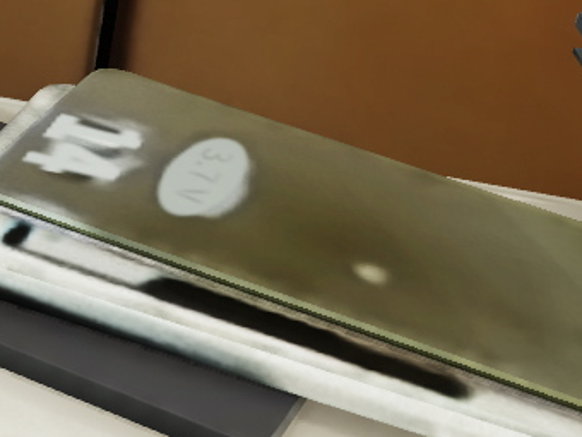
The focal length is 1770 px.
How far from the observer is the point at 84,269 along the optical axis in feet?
0.948

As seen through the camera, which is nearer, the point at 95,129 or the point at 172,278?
the point at 172,278

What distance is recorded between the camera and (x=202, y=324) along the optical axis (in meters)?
0.282

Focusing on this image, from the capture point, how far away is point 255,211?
309mm

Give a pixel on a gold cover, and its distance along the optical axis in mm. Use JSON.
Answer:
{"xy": [581, 305], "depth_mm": 303}

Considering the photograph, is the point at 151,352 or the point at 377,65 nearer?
the point at 151,352

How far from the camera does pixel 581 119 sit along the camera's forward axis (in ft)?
1.517

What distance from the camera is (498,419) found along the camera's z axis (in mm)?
276

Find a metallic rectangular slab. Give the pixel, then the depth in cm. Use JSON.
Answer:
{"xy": [115, 302], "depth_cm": 28.3}

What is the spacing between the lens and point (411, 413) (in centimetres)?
27.8

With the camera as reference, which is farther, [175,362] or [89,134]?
[89,134]

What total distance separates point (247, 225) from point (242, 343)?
0.030 meters

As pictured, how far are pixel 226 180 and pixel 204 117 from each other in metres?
0.024

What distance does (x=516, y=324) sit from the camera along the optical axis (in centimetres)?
29.4

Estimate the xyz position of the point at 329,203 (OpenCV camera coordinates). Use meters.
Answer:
(0.007, -0.003, 0.317)

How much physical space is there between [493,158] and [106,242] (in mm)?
194

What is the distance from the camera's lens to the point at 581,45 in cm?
45.2

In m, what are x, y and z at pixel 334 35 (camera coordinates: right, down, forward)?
(0.011, -0.047, 0.451)

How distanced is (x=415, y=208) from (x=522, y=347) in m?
0.043
